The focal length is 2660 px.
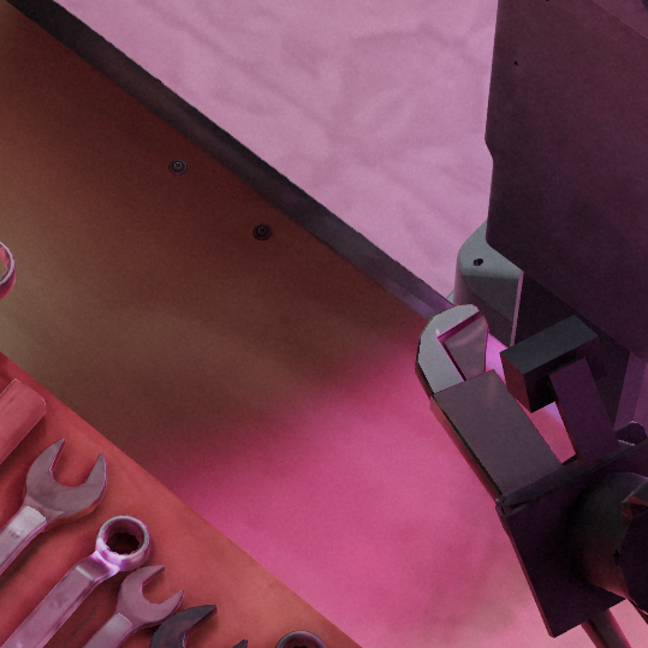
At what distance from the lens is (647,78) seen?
165.2 cm

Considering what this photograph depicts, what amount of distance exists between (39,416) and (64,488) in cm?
4.2

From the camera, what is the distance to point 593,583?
1271mm

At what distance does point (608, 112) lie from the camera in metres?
1.71

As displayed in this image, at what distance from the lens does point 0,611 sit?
4.253 feet

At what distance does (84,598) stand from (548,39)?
58.6 centimetres

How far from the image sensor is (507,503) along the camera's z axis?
1.28 meters

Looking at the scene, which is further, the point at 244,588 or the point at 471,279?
the point at 471,279

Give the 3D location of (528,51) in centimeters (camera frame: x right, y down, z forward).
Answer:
(13.3, -17.8, 173.2)

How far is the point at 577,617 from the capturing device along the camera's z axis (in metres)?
1.27

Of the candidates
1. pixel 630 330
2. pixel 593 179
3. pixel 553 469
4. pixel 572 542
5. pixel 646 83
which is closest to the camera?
pixel 572 542

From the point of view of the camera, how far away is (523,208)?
1.89m

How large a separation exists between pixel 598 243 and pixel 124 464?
0.60 metres

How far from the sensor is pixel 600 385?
6.710ft

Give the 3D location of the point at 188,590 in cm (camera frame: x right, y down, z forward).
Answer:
(-6.7, 13.1, 130.2)

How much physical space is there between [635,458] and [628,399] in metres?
0.77

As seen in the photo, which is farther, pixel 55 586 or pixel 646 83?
pixel 646 83
